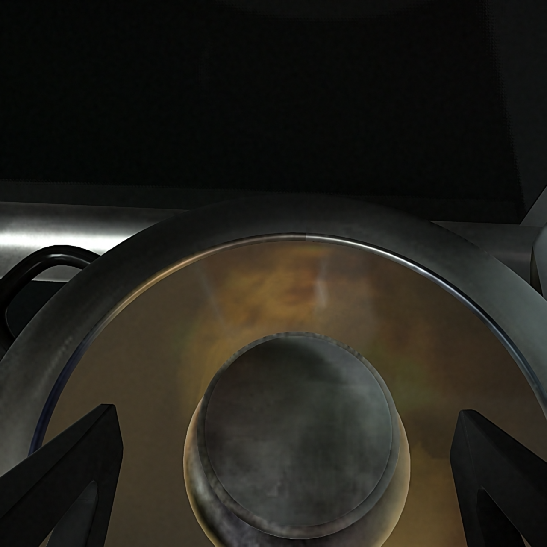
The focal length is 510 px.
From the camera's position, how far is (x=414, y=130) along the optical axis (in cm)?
31.7

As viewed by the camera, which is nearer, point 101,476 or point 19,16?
point 101,476

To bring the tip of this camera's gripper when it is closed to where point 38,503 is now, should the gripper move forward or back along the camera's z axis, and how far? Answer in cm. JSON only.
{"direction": "back", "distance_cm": 3.4}

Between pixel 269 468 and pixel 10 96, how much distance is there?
0.31 metres

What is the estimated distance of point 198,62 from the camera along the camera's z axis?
0.28 metres

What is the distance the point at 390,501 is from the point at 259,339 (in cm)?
5.4

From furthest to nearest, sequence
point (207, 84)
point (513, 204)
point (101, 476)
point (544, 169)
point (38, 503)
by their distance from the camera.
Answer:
point (513, 204) → point (544, 169) → point (207, 84) → point (101, 476) → point (38, 503)

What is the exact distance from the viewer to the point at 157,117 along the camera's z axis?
32.3 cm

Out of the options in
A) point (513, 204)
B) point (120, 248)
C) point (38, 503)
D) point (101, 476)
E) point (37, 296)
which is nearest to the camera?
point (38, 503)

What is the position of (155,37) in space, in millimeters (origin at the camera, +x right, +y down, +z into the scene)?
(-63, -126, 272)

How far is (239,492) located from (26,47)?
0.920 feet

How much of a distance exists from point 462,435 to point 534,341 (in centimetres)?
7.9

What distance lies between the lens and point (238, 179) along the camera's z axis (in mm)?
372

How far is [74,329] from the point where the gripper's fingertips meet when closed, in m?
0.10

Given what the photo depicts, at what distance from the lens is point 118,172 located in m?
0.38

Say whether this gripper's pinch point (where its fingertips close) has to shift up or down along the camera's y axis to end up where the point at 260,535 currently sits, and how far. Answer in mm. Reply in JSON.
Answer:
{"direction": "down", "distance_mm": 31}

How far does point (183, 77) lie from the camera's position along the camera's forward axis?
0.967 ft

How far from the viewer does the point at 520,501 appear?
78 mm

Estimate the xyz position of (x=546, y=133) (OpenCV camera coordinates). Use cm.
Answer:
(16.6, -8.5, 31.1)

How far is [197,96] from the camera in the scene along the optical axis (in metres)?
0.31

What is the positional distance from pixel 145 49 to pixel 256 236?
0.16 m

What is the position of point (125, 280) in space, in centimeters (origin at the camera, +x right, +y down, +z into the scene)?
(-5.2, 0.2, 17.9)

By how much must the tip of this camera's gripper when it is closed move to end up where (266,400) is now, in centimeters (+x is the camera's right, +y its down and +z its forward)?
(-0.4, -0.5, 0.4)

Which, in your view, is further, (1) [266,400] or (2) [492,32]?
(2) [492,32]

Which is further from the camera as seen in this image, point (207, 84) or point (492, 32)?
point (207, 84)

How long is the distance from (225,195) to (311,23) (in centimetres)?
15.8

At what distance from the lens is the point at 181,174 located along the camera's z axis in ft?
1.22
